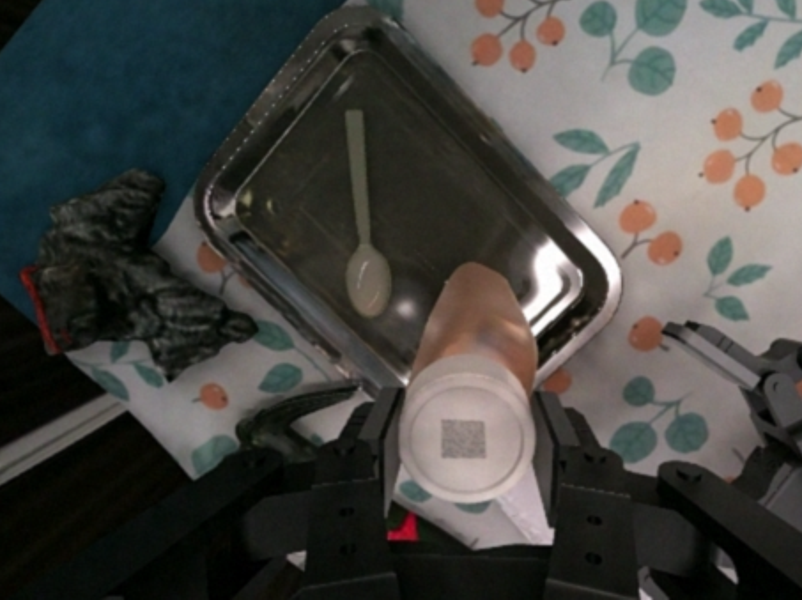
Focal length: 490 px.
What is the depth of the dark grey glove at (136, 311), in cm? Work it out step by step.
True span ≈ 13.9 cm
Edge pixels: (75, 196), (174, 380)
Span in the image = √((174 − 75)² + (380 − 196)²) = 209 px
Depth = focal length × true span ÷ span in the image = 490 × 13.9 ÷ 209 = 32.6 cm
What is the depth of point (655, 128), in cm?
32.2
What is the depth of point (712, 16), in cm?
31.0
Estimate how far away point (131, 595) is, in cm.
7.3
